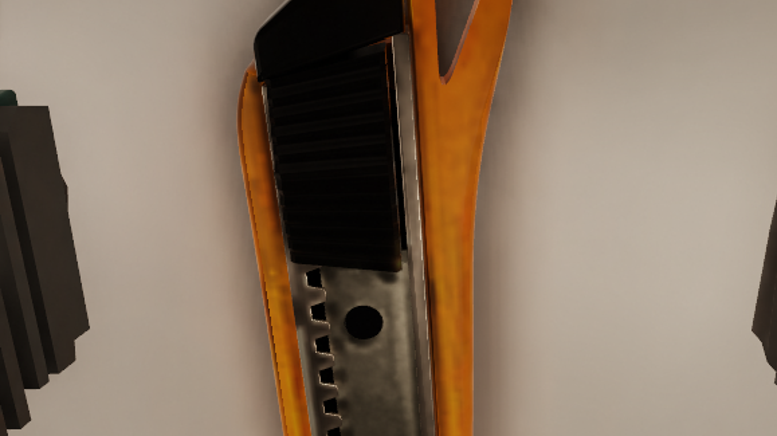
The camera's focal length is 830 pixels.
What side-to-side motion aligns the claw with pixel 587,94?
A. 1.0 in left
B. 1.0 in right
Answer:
B.
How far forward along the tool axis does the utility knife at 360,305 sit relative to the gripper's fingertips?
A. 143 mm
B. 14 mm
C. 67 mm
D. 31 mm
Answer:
D.
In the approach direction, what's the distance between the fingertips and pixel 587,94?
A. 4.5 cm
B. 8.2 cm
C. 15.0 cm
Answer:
A.
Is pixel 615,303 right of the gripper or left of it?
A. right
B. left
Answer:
A.
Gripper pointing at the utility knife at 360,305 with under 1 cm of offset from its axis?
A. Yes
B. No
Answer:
B.
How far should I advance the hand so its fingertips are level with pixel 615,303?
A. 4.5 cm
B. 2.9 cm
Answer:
A.
